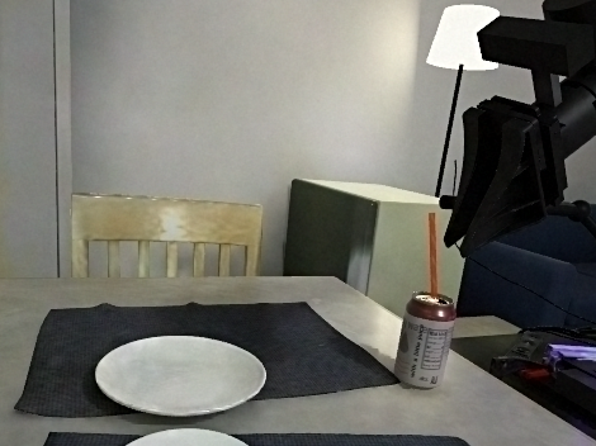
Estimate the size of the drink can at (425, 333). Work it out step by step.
Actual span: about 12.2 cm
Edges: (415, 388), (433, 297)
Apparent span = sqrt((433 - 415)^2 + (388 - 297)^2) = 93 px
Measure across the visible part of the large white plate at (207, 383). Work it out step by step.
Actual span: about 19.4 cm
Edges: (95, 376), (266, 376)
Apparent span = 266 - 95 = 171 px
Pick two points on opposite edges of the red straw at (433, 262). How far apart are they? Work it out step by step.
Actual span: about 11.3 cm
Edges: (432, 213), (434, 298)
Apparent span = sqrt((434 - 432)^2 + (298 - 213)^2) = 85 px
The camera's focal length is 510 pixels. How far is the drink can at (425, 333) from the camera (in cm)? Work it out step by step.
Distance from the camera = focal length * actual span / apparent span = 510 * 12.2 / 93 = 66.9 cm
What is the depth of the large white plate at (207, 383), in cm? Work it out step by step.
Distance from the camera = focal length * actual span / apparent span = 510 * 19.4 / 171 = 57.9 cm
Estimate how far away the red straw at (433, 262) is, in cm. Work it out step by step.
Distance from the camera = focal length * actual span / apparent span = 510 * 11.3 / 85 = 67.8 cm
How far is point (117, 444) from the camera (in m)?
0.495
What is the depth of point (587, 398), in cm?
69.4
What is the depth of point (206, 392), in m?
0.600
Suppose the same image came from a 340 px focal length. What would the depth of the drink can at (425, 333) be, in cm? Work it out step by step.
Distance from the camera = focal length * actual span / apparent span = 340 * 12.2 / 93 = 44.6 cm
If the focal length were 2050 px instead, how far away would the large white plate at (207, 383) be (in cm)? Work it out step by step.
Distance from the camera = focal length * actual span / apparent span = 2050 * 19.4 / 171 = 232.6 cm
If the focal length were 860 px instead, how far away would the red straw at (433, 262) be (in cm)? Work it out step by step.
Distance from the camera = focal length * actual span / apparent span = 860 * 11.3 / 85 = 114.3 cm
